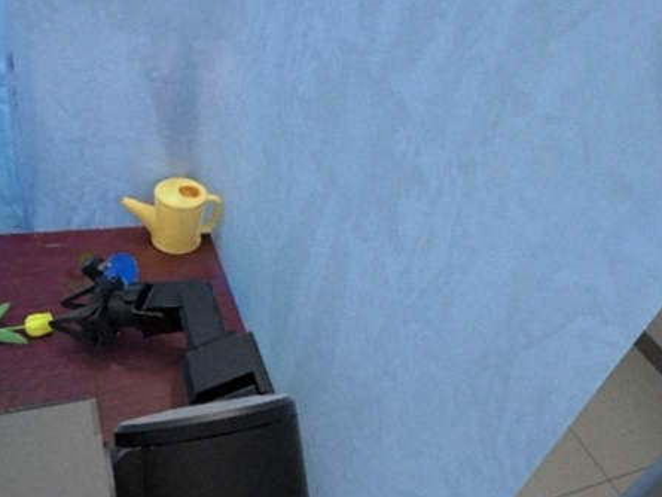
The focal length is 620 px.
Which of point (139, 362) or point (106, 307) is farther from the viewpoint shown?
point (139, 362)

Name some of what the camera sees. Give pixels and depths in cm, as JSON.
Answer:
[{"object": "yellow watering can", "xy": [167, 228], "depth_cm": 119.2}]

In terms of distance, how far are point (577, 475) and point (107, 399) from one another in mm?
1596

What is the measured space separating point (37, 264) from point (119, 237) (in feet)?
0.528

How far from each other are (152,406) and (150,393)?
0.082 feet

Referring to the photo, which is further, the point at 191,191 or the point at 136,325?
the point at 191,191

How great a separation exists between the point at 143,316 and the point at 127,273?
245 millimetres

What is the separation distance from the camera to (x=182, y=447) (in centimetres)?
36.4

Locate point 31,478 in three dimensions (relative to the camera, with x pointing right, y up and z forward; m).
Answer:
(-0.159, -0.122, 0.334)

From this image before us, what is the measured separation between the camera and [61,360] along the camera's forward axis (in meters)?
0.983

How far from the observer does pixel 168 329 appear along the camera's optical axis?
0.953 metres

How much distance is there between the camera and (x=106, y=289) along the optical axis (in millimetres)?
957

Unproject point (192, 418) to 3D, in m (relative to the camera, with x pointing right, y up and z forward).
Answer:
(-0.081, -0.100, 0.368)

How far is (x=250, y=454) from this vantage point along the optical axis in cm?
37.2

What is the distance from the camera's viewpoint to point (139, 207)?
1.170 metres

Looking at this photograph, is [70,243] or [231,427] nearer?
[231,427]

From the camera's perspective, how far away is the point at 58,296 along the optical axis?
107.9cm

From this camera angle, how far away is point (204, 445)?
36.4cm
